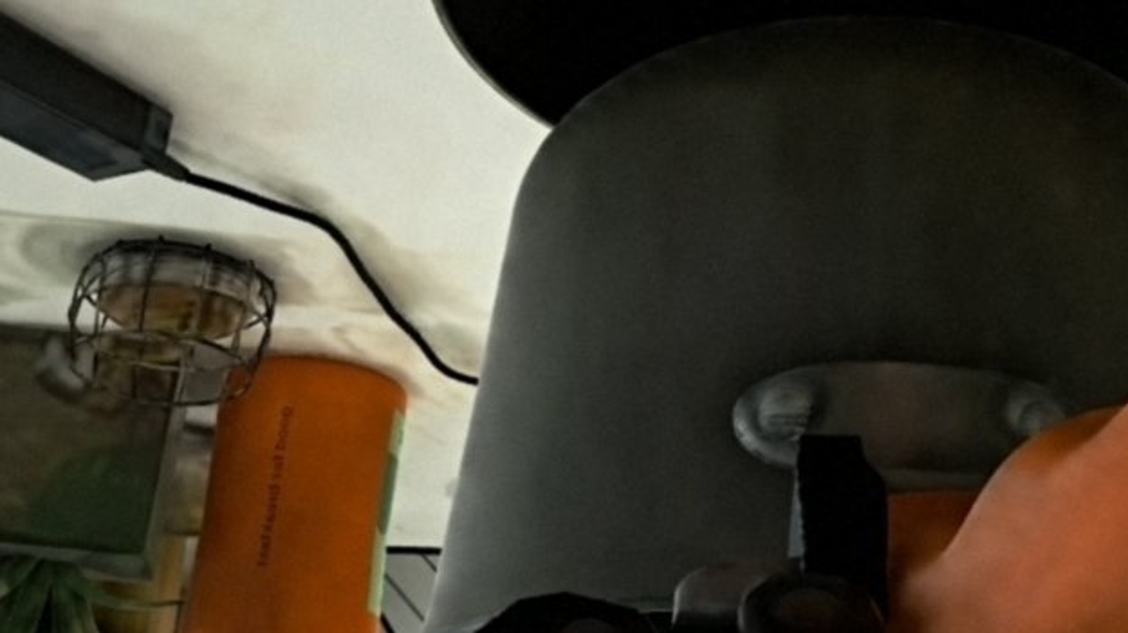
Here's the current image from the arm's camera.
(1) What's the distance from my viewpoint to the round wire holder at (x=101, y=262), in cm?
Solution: About 90.7 cm
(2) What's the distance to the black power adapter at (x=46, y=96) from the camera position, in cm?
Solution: About 67.1 cm
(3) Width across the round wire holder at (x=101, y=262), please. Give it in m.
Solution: About 0.120 m
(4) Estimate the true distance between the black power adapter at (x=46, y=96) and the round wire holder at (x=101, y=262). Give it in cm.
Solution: About 25.6 cm
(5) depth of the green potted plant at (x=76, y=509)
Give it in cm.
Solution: About 99.1 cm
